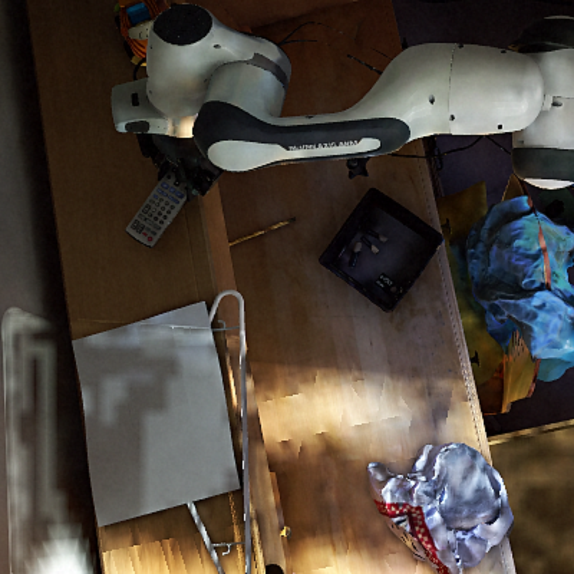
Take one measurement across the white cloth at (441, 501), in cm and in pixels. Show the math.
Physical span ≈ 22.0 cm
Edge pixels: (423, 446), (463, 569)
Span in pixels = √((463 - 423)² + (569 - 446)²) = 129 px
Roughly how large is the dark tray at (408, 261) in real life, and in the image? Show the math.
Physical span ≈ 17.5 cm
Edge pixels: (353, 288), (410, 211)
Span in pixels = √((410 - 353)² + (288 - 211)²) = 96 px
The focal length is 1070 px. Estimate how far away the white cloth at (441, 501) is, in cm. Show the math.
Depth = focal length × physical span / span in pixels = 1070 × 22.0 / 129 = 182.5 cm
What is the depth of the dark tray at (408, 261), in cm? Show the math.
Depth = focal length × physical span / span in pixels = 1070 × 17.5 / 96 = 195.1 cm
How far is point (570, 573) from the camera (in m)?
2.000
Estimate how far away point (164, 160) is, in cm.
152.2
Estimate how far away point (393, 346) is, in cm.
196.2
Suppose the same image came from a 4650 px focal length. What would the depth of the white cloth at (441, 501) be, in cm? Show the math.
Depth = focal length × physical span / span in pixels = 4650 × 22.0 / 129 = 793.0 cm
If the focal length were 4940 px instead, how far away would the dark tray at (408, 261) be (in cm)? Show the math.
Depth = focal length × physical span / span in pixels = 4940 × 17.5 / 96 = 900.5 cm
